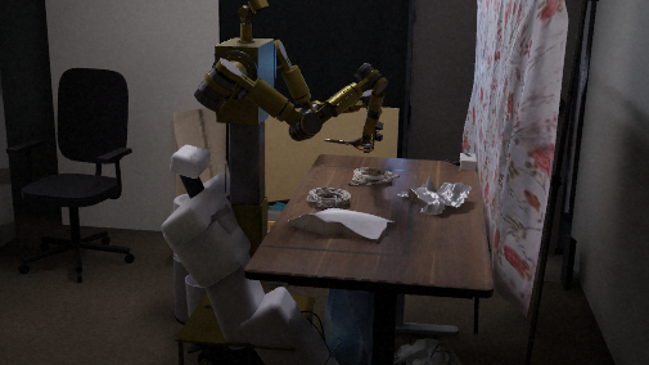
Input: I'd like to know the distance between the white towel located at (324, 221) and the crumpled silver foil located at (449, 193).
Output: 0.6 metres.
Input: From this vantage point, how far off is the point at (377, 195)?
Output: 3.1 metres.
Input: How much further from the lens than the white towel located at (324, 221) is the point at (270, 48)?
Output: 0.5 metres.
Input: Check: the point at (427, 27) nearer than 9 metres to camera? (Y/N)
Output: Y.
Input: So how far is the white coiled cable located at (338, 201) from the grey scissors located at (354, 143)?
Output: 0.3 metres.
